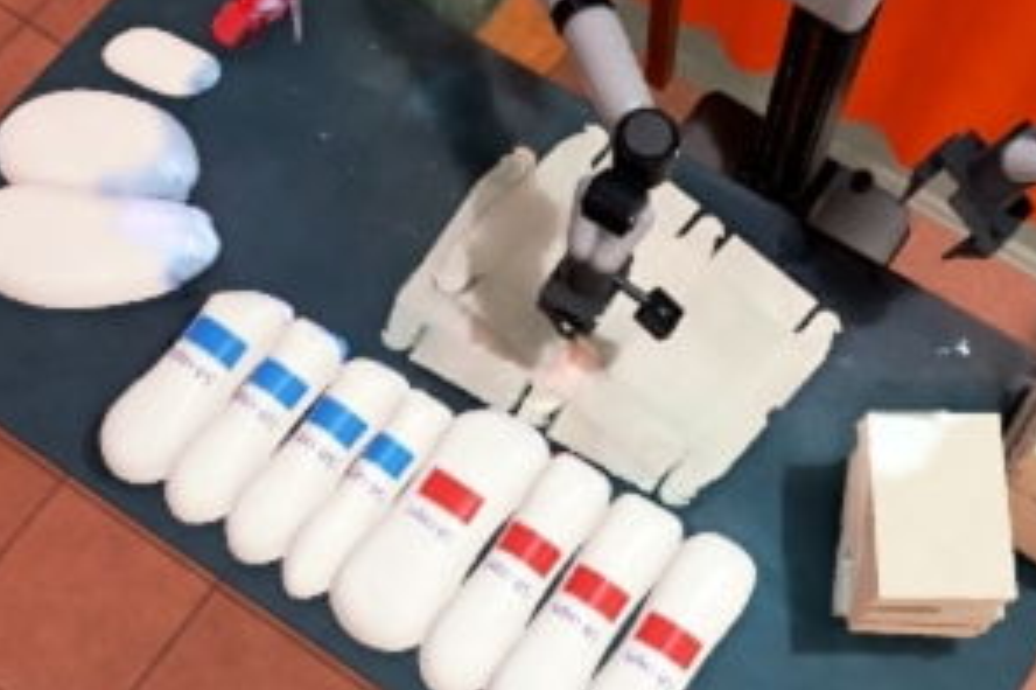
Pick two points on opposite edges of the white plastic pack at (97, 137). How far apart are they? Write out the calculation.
Physical size ≈ 12.8 cm
Edges: (93, 192), (102, 91)
Apparent size = √((102 − 93)² + (192 − 91)²) = 101 px
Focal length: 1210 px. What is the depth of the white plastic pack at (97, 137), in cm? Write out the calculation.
Distance = focal length × physical size / apparent size = 1210 × 12.8 / 101 = 153.3 cm
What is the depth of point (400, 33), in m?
1.571
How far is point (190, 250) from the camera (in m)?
1.423
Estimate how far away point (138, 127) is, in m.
1.459
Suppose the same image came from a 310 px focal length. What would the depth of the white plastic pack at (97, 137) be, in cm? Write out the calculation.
Distance = focal length × physical size / apparent size = 310 × 12.8 / 101 = 39.3 cm
